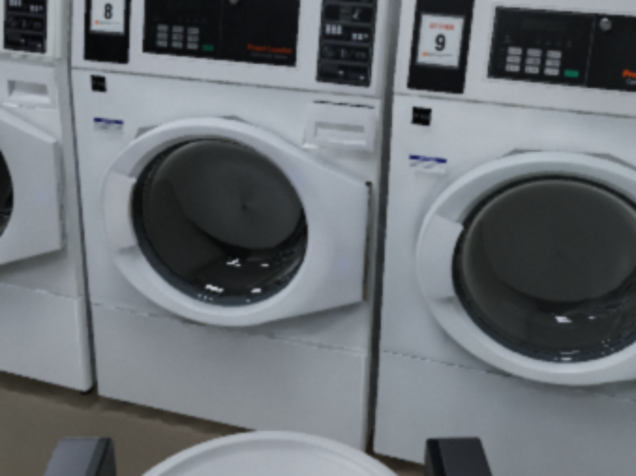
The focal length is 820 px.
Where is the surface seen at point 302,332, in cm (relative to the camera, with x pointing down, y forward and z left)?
(20.3, 182.4, 3.4)

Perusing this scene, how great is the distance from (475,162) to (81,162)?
0.862 meters

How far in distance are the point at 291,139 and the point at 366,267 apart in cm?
30.1

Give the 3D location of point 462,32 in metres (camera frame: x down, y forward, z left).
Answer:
(-0.379, 1.495, -0.266)

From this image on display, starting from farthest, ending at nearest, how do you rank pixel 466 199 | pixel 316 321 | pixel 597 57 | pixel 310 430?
pixel 310 430 → pixel 316 321 → pixel 466 199 → pixel 597 57

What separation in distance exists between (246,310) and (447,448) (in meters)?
1.713

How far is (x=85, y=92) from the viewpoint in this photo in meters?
1.741

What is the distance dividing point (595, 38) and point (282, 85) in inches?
23.04

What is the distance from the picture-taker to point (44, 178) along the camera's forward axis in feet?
5.893

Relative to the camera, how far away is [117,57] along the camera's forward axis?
1.679 m

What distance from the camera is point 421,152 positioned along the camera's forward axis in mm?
1601

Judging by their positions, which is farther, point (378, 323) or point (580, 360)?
point (378, 323)

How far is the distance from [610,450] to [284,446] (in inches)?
69.52

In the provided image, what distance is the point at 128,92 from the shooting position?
170.9 centimetres

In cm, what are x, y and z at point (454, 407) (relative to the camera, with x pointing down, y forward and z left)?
(35.8, 180.6, -29.1)

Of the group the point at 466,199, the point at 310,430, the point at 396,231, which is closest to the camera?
the point at 466,199

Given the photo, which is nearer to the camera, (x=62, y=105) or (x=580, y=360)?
(x=580, y=360)

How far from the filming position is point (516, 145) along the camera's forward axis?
5.025 feet

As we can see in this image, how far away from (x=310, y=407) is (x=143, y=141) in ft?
2.316

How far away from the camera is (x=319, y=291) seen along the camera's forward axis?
173.4 centimetres

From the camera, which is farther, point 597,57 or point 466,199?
point 466,199

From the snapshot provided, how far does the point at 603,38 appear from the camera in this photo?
4.680 feet

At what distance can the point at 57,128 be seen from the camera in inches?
69.80
